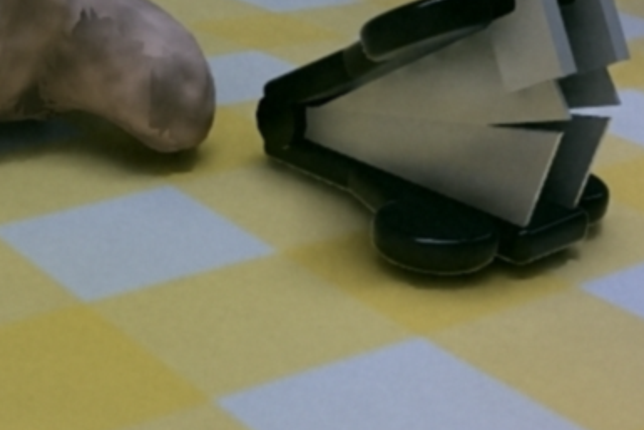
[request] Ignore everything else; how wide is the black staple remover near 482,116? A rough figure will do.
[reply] About 5 cm
